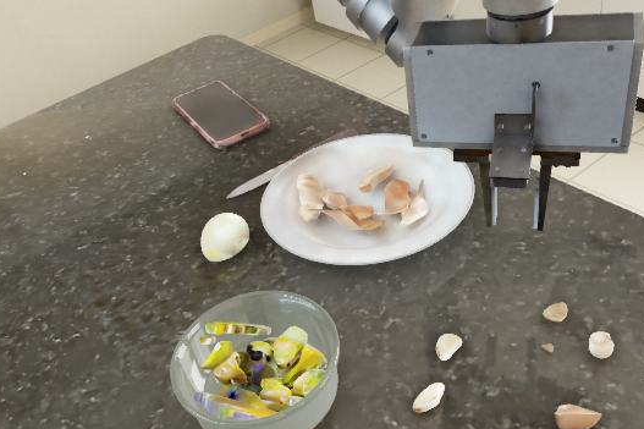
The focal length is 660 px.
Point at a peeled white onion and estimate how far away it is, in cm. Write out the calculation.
Location: (227, 229)
Edge pixels: (201, 237), (248, 237)
Size in pixels = 248 - 201 = 47 px
Real size ≈ 5.1 cm
Distance = focal length * real size / size in pixels = 660 * 5.1 / 47 = 71.6 cm
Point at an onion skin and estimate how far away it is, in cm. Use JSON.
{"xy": [365, 221], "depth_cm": 69.3}
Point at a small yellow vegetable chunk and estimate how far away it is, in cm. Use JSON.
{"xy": [281, 395], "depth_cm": 51.2}
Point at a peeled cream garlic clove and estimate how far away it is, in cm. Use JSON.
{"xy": [420, 403], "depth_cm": 50.5}
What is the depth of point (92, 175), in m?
0.890
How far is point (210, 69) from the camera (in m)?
1.084
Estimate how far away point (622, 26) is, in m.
0.423
